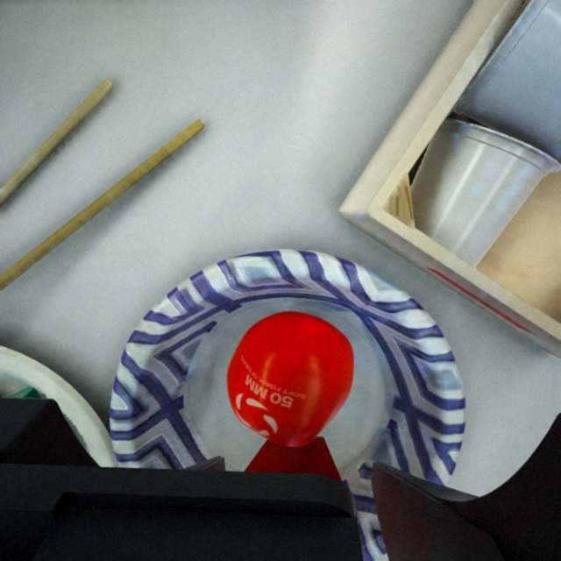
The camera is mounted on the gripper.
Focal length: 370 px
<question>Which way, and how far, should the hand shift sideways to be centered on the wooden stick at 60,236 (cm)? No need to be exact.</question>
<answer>left 11 cm</answer>
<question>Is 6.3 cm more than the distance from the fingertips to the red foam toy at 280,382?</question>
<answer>yes</answer>
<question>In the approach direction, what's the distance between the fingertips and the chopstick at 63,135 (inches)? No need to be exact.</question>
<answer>3 in</answer>
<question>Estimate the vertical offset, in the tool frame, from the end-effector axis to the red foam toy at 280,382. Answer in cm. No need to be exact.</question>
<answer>up 3 cm</answer>
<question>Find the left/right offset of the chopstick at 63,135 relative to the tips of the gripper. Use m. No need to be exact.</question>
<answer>left 0.11 m</answer>
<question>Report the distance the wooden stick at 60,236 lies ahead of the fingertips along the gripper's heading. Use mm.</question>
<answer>48 mm</answer>
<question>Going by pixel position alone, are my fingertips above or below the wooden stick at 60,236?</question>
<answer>below</answer>
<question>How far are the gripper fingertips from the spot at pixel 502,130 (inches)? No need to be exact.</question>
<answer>6 in</answer>
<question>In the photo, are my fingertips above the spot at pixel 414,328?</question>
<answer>no</answer>
